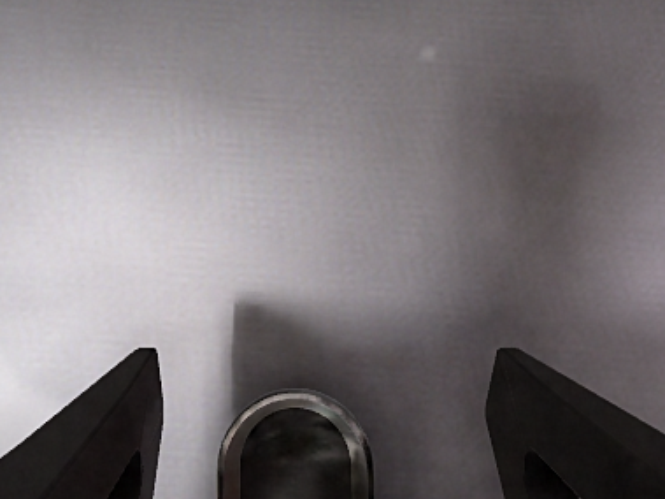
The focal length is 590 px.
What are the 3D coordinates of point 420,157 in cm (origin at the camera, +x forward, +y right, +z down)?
(13.4, 1.9, -2.1)

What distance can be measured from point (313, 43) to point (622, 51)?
7.1 cm

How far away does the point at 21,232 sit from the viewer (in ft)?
0.41

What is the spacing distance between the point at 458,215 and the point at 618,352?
0.05 m

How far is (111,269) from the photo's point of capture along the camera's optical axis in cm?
12.8

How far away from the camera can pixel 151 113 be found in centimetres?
12.8

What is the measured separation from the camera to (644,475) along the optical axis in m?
0.06

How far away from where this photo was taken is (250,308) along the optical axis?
0.429 feet

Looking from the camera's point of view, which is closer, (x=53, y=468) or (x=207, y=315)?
(x=53, y=468)

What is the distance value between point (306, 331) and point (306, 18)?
71 mm

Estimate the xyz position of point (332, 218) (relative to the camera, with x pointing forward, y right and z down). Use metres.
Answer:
(0.132, -0.001, -0.007)

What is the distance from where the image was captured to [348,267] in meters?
0.13

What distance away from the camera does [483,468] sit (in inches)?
5.35

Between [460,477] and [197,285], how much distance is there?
0.07 meters

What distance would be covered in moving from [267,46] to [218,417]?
0.08 metres

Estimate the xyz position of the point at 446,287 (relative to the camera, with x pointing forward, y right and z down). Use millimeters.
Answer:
(135, 25, 8)

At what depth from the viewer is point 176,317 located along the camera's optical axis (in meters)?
0.13

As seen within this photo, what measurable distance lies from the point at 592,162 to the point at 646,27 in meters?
0.03

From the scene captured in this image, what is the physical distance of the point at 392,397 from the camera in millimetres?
134
